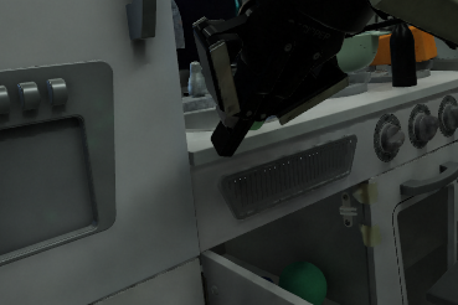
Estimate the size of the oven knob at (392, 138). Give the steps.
Actual span ≈ 3.2 cm
Edge pixels: (392, 125), (392, 152)
Span in the image = 152 - 125 = 27 px
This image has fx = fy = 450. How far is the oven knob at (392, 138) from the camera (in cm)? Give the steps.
Depth = focal length * actual span / span in the image = 450 * 3.2 / 27 = 53.3 cm
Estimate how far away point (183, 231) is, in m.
0.370
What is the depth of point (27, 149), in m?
0.299
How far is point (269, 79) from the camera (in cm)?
29.4
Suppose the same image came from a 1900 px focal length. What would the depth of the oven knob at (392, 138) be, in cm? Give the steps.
Depth = focal length * actual span / span in the image = 1900 * 3.2 / 27 = 225.2 cm
